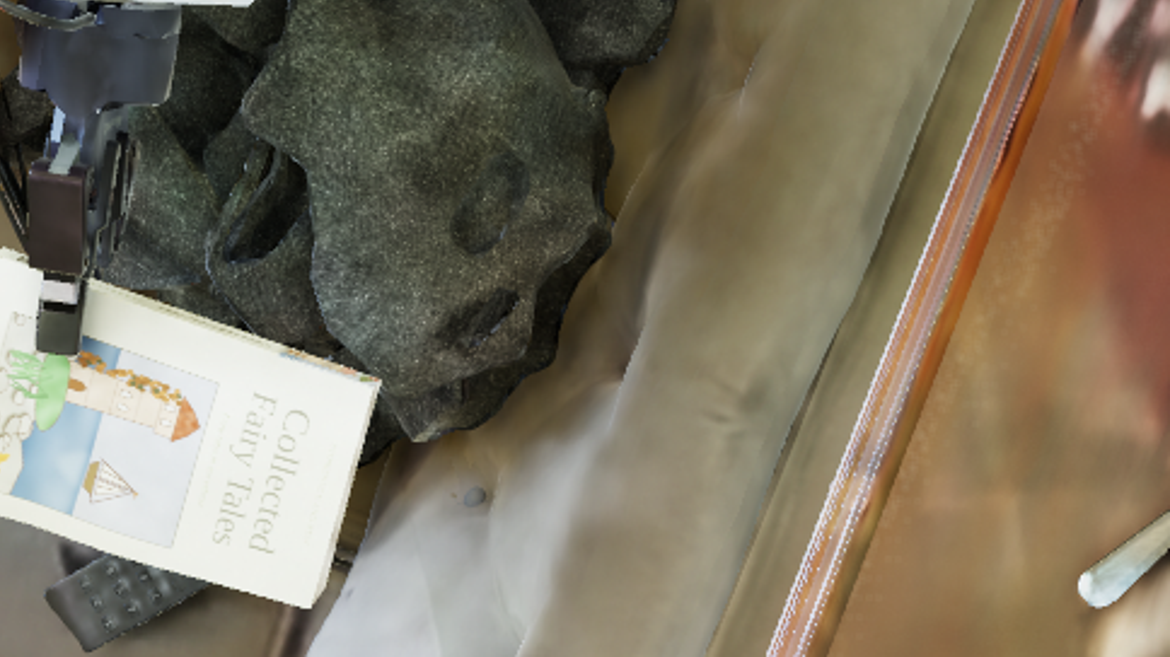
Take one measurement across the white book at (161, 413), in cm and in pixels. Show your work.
True span ≈ 12.7 cm
Edge pixels: (115, 552), (194, 314)
Span in pixels = sqrt((194 - 115)^2 + (552 - 314)^2) = 251 px
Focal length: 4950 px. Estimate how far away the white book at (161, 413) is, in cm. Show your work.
Distance from the camera = focal length * true span / span in pixels = 4950 * 12.7 / 251 = 250.5 cm
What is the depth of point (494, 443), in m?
2.658
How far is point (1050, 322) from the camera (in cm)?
213.5
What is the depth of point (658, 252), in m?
2.543
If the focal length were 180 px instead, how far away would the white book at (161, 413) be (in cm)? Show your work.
Distance from the camera = focal length * true span / span in pixels = 180 * 12.7 / 251 = 9.1 cm
